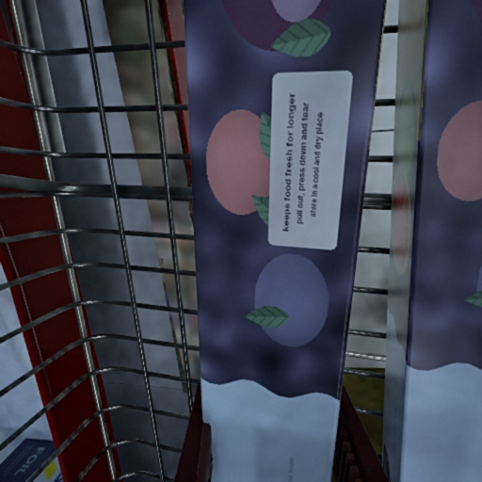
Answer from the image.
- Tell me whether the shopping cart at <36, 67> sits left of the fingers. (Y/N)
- Y
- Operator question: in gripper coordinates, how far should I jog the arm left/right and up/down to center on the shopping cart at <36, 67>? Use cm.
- 11.2cm to the left and 13.0cm up
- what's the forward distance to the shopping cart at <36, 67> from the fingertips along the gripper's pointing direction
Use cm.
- 8.5cm
